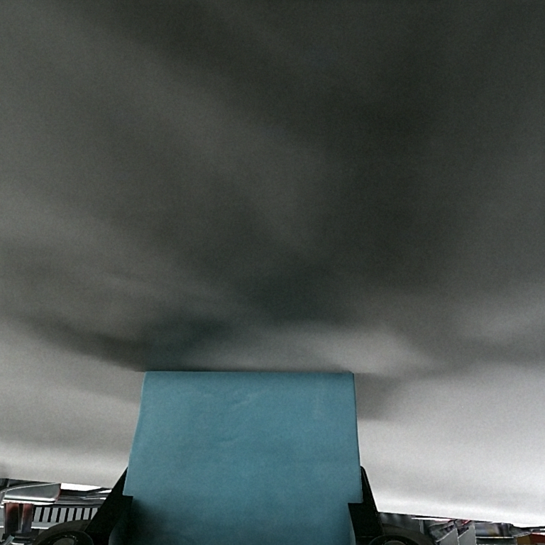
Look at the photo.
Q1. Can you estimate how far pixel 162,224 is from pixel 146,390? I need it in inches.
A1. 3.1 in.

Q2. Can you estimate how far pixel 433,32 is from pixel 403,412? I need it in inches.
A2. 6.1 in.

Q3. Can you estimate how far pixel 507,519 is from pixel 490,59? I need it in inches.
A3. 36.3 in.

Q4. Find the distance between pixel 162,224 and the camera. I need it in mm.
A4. 75 mm.

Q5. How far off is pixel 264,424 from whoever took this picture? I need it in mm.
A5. 133 mm.

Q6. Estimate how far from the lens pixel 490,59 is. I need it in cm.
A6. 4.9 cm.

